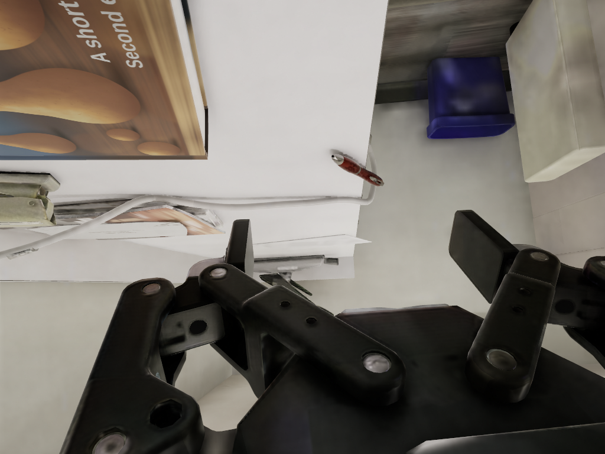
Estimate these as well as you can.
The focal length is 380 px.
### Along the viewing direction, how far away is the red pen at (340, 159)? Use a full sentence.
Looking through the camera, the red pen at (340, 159) is about 0.37 metres away.

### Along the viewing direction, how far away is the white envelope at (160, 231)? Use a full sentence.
Looking through the camera, the white envelope at (160, 231) is about 0.65 metres away.

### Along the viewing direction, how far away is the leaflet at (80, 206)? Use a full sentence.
Looking through the camera, the leaflet at (80, 206) is about 0.54 metres away.

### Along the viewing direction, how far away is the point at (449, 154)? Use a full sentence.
Looking through the camera, the point at (449, 154) is about 1.84 metres away.

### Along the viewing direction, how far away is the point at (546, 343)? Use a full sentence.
Looking through the camera, the point at (546, 343) is about 1.66 metres away.

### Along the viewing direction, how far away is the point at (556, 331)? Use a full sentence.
Looking through the camera, the point at (556, 331) is about 1.66 metres away.

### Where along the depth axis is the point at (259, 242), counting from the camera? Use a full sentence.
From where the picture was taken, the point at (259, 242) is about 1.10 metres away.

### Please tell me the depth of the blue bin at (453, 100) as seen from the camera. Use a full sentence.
The image puts the blue bin at (453, 100) at a depth of 1.68 metres.

